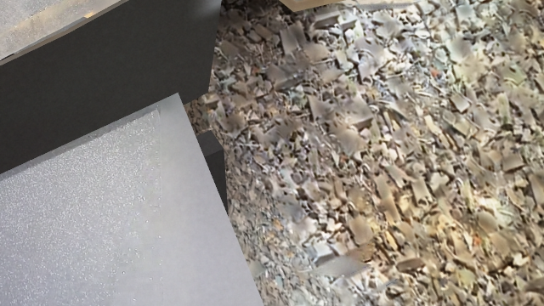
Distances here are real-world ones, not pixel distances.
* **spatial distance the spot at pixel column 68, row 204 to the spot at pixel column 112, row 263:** 0.5 feet
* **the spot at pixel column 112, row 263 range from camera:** 14.4 feet
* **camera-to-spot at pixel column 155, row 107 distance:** 14.8 feet
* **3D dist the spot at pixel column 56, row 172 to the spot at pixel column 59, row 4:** 1.2 feet
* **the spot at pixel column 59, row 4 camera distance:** 14.2 feet
